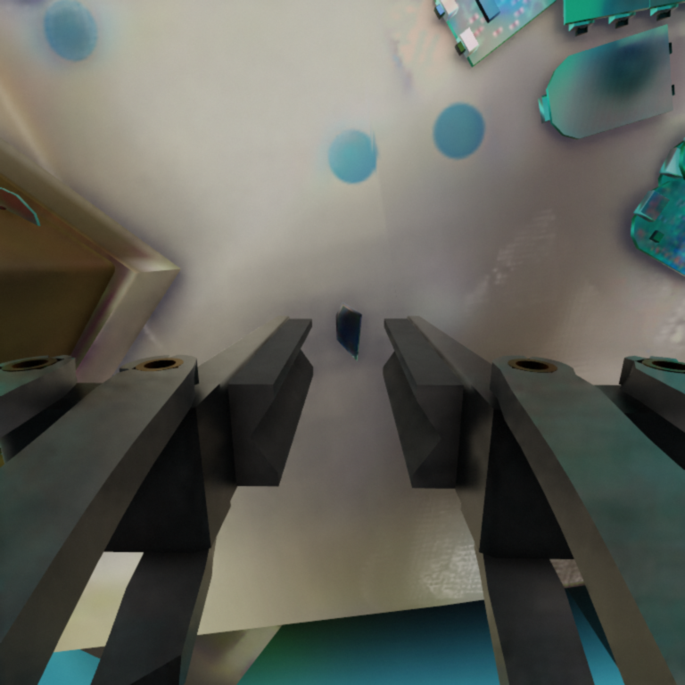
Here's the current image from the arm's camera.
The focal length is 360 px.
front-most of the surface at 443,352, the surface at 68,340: the surface at 443,352
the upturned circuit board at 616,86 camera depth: 11 centimeters
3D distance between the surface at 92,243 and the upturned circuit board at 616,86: 17 centimeters
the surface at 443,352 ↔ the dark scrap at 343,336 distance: 6 centimeters
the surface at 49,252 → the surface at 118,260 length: 2 centimeters
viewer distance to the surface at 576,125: 12 centimeters
